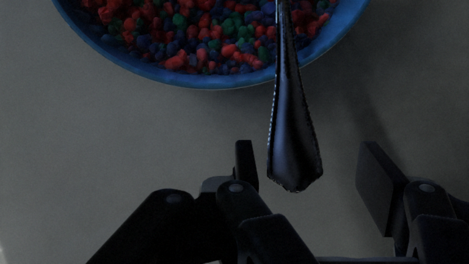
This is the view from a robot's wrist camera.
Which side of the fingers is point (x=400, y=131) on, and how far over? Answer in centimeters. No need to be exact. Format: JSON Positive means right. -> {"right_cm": 7}
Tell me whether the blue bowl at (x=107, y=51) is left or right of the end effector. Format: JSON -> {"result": "left"}
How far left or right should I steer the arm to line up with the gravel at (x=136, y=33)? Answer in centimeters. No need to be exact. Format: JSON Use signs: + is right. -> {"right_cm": -8}
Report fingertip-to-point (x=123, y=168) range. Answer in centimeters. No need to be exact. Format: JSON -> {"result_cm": 12}
